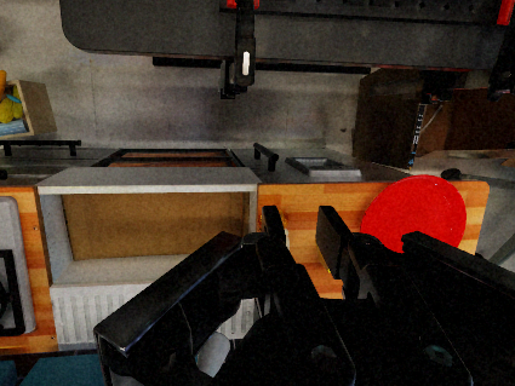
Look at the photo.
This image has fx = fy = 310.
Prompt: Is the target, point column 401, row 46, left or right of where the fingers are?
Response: Right.

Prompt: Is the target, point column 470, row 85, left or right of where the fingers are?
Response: Right.

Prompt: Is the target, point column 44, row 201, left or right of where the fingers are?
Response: Left.

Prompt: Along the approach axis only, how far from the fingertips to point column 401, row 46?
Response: Around 19.3 cm.

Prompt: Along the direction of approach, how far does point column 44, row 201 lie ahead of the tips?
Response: Around 27.6 cm.

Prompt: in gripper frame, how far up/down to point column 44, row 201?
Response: 10.3 cm down.

